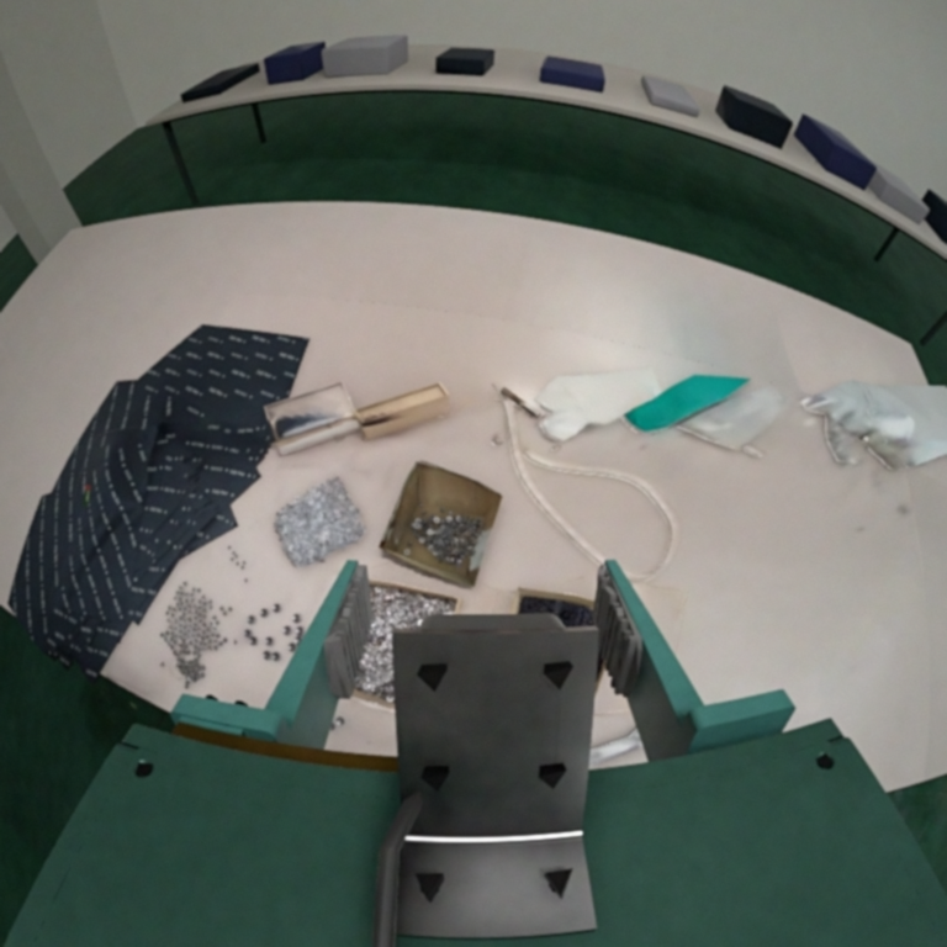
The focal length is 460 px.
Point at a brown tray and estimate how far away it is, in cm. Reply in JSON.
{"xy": [424, 479], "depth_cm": 66.9}
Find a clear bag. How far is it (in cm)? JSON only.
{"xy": [730, 427], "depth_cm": 75.3}
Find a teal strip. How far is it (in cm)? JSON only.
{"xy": [693, 392], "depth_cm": 77.7}
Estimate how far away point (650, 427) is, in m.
0.74
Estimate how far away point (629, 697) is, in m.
0.12
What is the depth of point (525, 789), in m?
0.06
